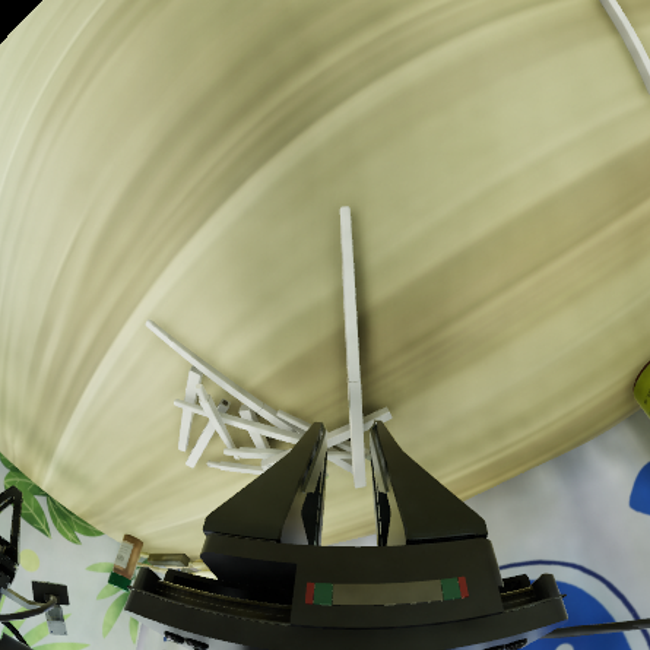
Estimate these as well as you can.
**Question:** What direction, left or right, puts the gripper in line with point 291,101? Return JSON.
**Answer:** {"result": "left"}

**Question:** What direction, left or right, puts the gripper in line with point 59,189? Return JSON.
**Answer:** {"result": "left"}

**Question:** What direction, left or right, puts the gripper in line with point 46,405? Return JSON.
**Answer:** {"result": "left"}

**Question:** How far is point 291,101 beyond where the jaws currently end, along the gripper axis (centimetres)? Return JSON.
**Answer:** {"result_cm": 2.2}

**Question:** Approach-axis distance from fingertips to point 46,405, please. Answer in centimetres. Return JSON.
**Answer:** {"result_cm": 4.3}

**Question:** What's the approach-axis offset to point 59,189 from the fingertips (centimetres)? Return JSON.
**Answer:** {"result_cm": 2.3}

